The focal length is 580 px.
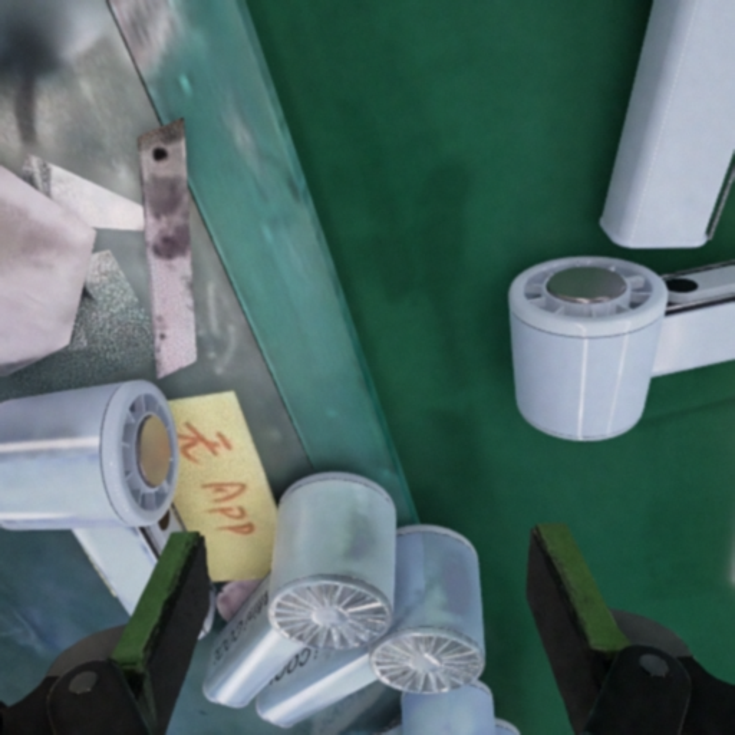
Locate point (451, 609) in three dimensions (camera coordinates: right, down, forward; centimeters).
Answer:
(3.8, 11.1, 26.5)

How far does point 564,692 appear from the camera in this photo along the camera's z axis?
118 mm

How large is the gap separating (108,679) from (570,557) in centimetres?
9.4

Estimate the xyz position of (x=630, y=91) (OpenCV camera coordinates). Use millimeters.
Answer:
(102, -107, 224)

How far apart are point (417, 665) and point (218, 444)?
0.139m

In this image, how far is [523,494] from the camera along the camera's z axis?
331 mm

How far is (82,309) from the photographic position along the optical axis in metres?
0.239

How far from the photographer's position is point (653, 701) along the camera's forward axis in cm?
9.2

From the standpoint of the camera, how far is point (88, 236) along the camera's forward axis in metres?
0.220

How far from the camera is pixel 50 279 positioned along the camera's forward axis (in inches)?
8.66

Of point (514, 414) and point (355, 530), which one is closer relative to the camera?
point (355, 530)

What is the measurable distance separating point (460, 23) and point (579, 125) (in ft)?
0.201

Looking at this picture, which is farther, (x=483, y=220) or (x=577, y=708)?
(x=483, y=220)

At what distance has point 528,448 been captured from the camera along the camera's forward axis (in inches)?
12.34

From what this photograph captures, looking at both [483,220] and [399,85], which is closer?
[399,85]

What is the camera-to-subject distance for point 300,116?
0.737ft
